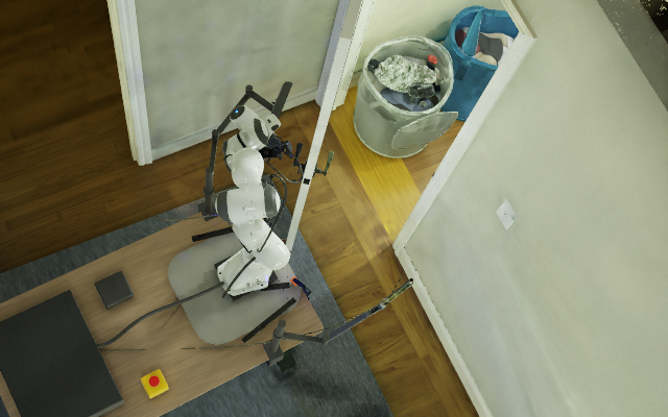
Operator: Estimate how far from the lens the hamper at <387, 120> is. Roughly is fine.
Robot: Roughly 4.7 m from the viewpoint.
Operator: How far apart, point to point, are the hamper at <387, 120> and the surface at <220, 337>? Roughly is fine.
Robot: They're about 1.5 m apart.
Operator: Distance of the door at <312, 164> from the lens? Roughly is fine.
Robot: The door at <312, 164> sits about 3.7 m away.
Operator: Which one is deeper in the image, the surface at <634, 285> or the mottled cloth at <395, 78>?
Robot: The mottled cloth at <395, 78>, I'd say.
Operator: What's the depth to the small computer at <114, 296>? Roughly is fine.
Robot: Around 3.7 m.
Operator: Estimate how far from the lens the emergency stop box at <153, 379> is. Roughly is fine.
Robot: The emergency stop box at <153, 379> sits about 3.5 m away.
